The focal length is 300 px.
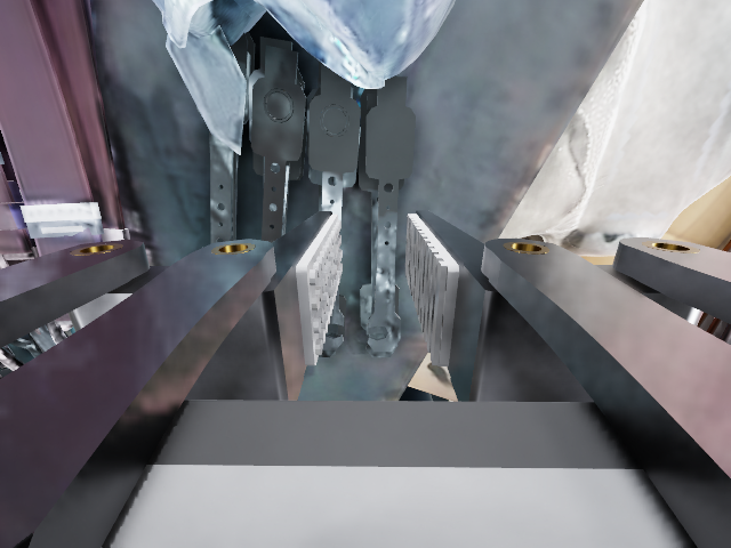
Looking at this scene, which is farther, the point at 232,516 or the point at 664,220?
the point at 664,220

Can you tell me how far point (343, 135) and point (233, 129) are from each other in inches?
2.29

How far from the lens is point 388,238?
0.19 m

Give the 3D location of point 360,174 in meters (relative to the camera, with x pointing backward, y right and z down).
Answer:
(-0.181, -0.003, -0.061)

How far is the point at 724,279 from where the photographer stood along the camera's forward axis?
31mm

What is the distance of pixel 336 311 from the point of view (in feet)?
0.69

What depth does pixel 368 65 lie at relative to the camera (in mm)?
132

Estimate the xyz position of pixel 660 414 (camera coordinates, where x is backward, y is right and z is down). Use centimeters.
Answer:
(-1.5, 1.5, 0.7)

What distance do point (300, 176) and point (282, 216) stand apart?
0.03m

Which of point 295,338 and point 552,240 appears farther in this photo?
point 552,240

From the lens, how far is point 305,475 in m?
0.02

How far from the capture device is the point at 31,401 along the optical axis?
0.02 m

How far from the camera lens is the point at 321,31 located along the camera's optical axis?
11.6 centimetres

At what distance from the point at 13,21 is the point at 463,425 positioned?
238 millimetres

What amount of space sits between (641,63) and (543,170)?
7.6 cm

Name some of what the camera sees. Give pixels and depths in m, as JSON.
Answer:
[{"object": "tag", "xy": [282, 43], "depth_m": 0.152}, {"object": "flat grey strip", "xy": [270, 125], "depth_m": 0.164}, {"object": "flat grey plate", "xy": [375, 188], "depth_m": 0.185}]

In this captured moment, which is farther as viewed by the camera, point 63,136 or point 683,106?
point 683,106

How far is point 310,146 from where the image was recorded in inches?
6.64
